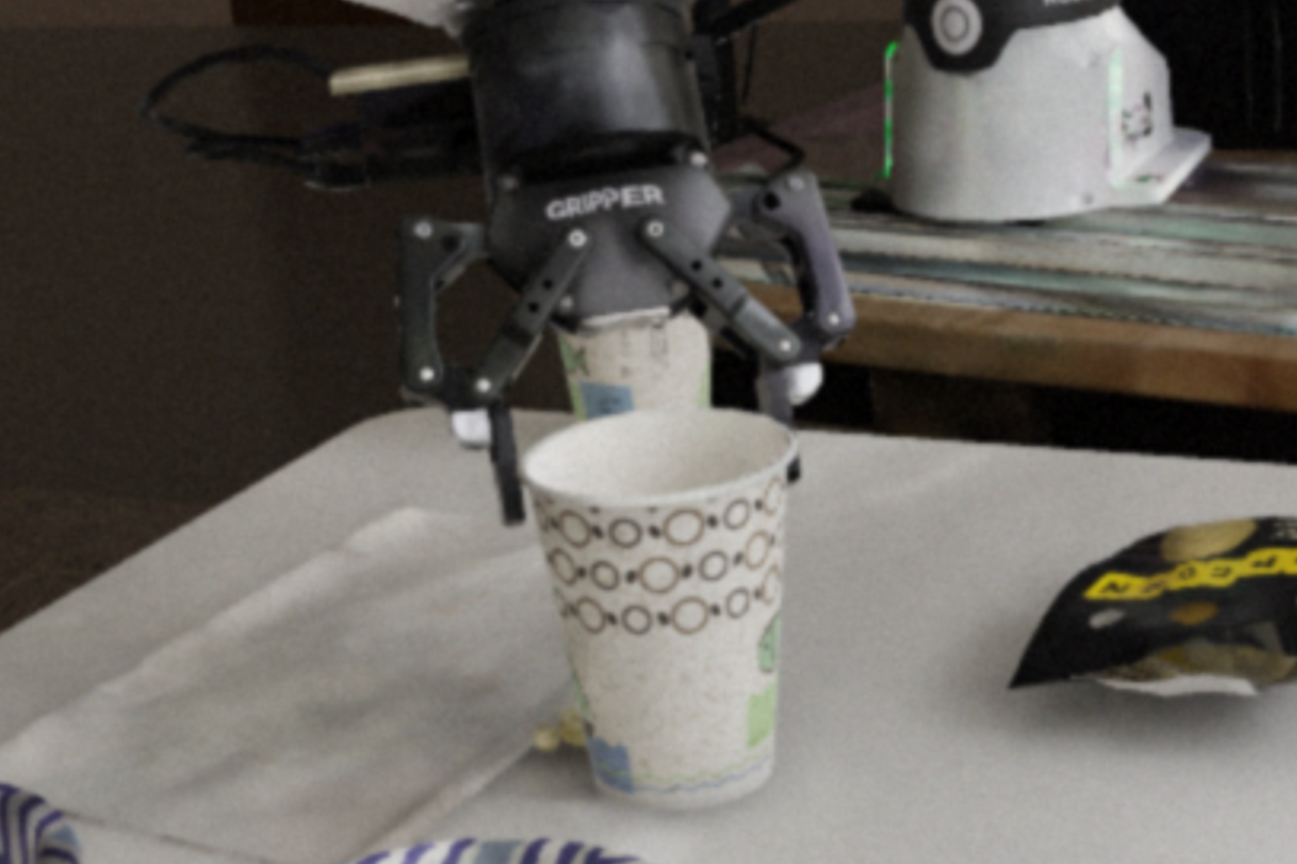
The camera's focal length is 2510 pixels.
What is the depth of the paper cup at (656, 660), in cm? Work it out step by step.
Real size ~ 13.3 cm
Edges: (656, 408), (656, 809)
Apparent size = 809 - 408 = 401 px
Distance from the camera = focal length * real size / apparent size = 2510 * 13.3 / 401 = 83.2 cm
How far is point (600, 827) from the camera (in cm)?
80.4
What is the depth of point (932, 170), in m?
1.410
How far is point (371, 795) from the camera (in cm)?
83.3
